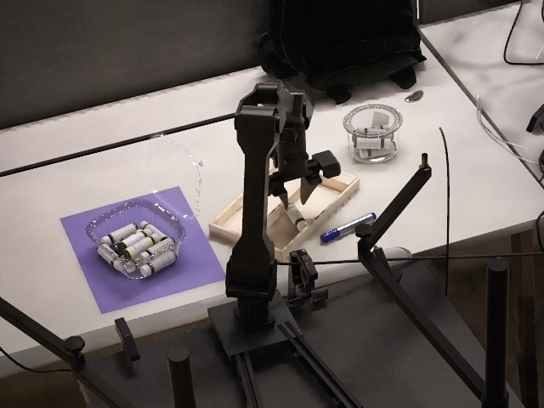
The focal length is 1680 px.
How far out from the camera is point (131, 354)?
120.58 inches

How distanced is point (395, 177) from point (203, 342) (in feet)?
2.095

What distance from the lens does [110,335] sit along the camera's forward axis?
126.24 inches

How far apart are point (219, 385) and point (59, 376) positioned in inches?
47.90

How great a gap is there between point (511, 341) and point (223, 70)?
0.996m

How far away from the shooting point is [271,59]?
3.832 meters

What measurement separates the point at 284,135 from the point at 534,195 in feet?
1.860

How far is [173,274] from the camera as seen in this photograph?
10.903 ft

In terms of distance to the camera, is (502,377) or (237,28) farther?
(237,28)

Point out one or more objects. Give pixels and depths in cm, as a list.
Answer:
- clear round tub [367,148]: 354.4 cm
- clear plastic box [159,217]: 337.0 cm
- blue marker [344,227]: 337.9 cm
- black backpack [354,57]: 372.3 cm

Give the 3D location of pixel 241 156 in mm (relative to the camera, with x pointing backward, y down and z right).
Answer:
(-3622, -102, -65)

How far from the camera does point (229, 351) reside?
9.993 ft

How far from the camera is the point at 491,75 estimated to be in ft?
12.491

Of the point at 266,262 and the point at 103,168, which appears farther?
the point at 103,168

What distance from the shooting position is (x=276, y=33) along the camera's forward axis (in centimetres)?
375.9

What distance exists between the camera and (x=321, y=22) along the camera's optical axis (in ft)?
12.057

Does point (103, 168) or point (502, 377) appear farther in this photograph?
point (103, 168)

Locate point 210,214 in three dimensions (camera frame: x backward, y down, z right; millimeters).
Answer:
(-3469, 22, -127)
